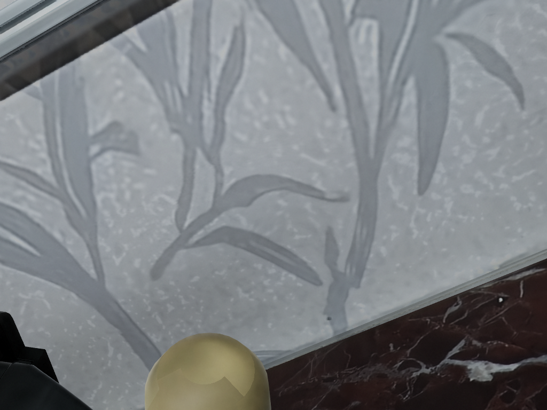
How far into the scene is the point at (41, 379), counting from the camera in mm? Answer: 164
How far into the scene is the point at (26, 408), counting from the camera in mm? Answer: 157
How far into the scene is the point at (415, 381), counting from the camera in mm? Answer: 491
